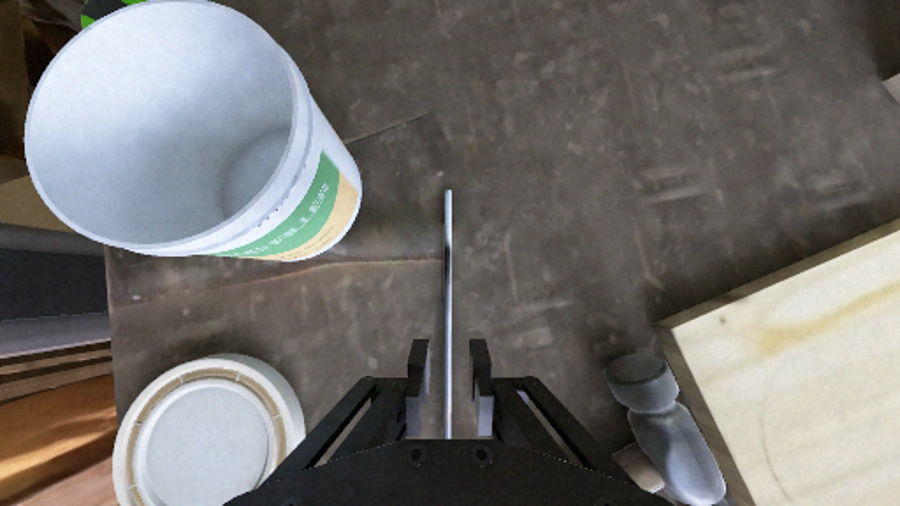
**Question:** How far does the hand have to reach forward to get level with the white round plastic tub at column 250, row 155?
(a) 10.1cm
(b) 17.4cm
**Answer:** (a)

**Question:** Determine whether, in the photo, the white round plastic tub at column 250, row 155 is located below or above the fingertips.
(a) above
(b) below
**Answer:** (a)

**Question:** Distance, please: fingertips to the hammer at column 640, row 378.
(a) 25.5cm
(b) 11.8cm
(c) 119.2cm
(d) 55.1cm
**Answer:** (b)

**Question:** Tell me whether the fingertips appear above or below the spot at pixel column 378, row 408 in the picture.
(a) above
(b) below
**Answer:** (a)

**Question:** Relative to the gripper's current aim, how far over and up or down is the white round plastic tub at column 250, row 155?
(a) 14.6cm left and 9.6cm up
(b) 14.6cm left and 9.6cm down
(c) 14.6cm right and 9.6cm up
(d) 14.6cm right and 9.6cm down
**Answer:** (a)

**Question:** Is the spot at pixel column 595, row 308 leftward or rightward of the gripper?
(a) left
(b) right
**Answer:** (b)

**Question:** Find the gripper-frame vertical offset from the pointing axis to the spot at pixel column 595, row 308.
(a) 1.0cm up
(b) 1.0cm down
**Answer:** (b)

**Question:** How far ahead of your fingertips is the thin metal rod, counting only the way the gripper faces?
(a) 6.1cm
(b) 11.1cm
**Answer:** (a)

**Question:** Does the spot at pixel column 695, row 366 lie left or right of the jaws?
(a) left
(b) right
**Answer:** (b)

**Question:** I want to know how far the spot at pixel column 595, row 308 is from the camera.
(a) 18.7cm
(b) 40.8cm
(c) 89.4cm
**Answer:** (a)

